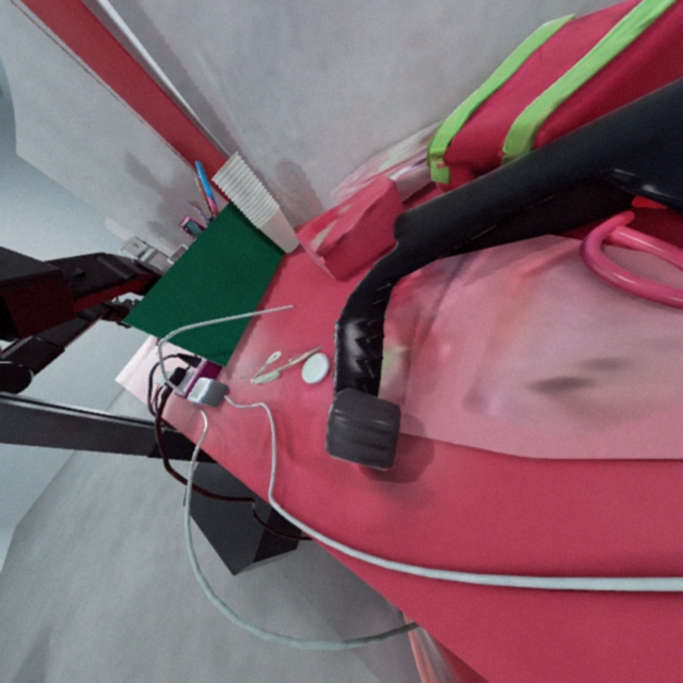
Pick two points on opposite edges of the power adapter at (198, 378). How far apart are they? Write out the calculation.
Real span: about 7.5 cm
Endpoints: (190, 401), (206, 359)
Apparent span = sqrt((206 - 190)^2 + (401 - 359)^2) = 45 px
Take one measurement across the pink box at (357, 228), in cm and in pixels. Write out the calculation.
Real span: about 14.8 cm
Endpoints: (313, 259), (401, 199)
Apparent span = sqrt((401 - 313)^2 + (259 - 199)^2) = 107 px
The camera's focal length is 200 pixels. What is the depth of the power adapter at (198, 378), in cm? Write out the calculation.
Distance from the camera = focal length * real span / apparent span = 200 * 7.5 / 45 = 33.3 cm
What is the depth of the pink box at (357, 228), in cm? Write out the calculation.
Distance from the camera = focal length * real span / apparent span = 200 * 14.8 / 107 = 27.7 cm
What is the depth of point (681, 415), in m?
0.097
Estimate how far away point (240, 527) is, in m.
0.714
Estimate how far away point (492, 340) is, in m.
0.158
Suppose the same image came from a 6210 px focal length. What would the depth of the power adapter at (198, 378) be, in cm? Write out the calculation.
Distance from the camera = focal length * real span / apparent span = 6210 * 7.5 / 45 = 1035.0 cm
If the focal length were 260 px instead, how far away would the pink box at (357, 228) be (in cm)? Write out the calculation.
Distance from the camera = focal length * real span / apparent span = 260 * 14.8 / 107 = 36.0 cm
